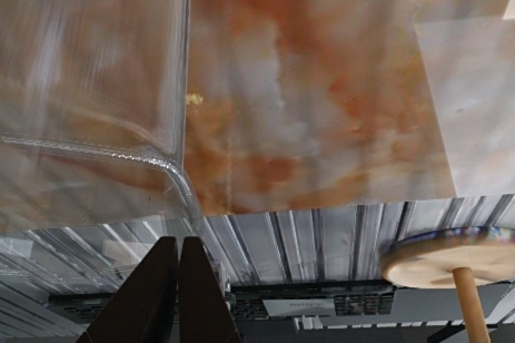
From the fingertips, the distance to the wooden mug stand near (456, 250) comes to 44.7cm.
